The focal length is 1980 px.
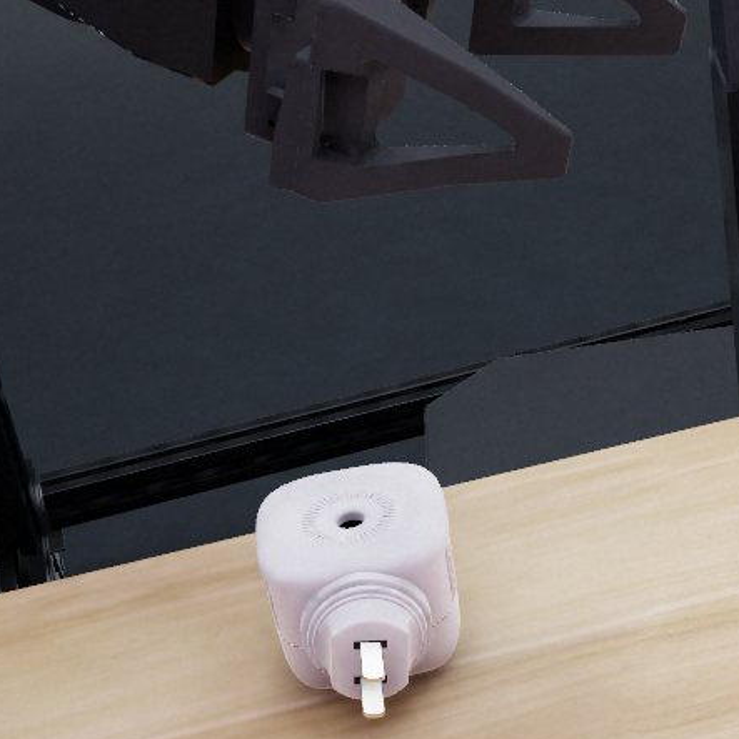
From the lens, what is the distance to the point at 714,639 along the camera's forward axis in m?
0.601

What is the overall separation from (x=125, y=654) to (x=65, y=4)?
20.9 cm

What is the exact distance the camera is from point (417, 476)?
2.036ft

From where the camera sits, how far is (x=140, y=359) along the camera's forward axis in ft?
7.413

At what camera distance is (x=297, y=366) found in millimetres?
2186

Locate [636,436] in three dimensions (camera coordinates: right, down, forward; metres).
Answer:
(0.203, 0.051, 1.500)

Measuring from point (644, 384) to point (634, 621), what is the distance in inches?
37.79

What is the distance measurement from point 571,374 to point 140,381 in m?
0.747

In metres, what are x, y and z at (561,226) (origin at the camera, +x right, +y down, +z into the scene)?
(0.231, -0.173, 2.380)

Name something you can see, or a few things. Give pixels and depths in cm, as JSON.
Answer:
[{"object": "white mosquito repellent heater", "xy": [399, 619], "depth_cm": 57.6}]

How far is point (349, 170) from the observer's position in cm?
57.5

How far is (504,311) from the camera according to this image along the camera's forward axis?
2.217 meters

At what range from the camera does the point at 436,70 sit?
551 millimetres

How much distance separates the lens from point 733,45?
1.143 meters
